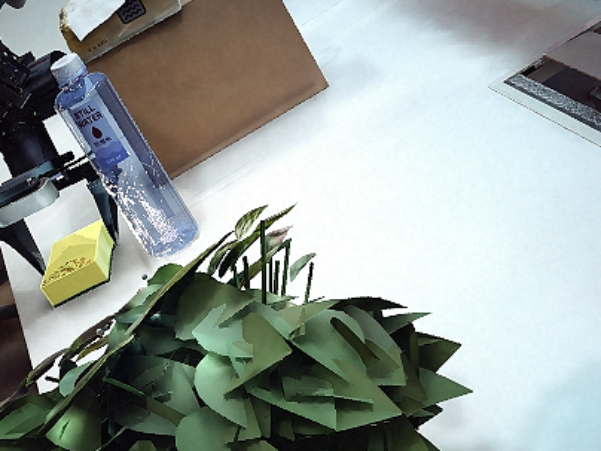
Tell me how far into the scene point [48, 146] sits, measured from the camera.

4.8 feet

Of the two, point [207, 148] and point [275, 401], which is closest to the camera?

point [275, 401]

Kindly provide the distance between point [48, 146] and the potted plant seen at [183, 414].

2.7 feet

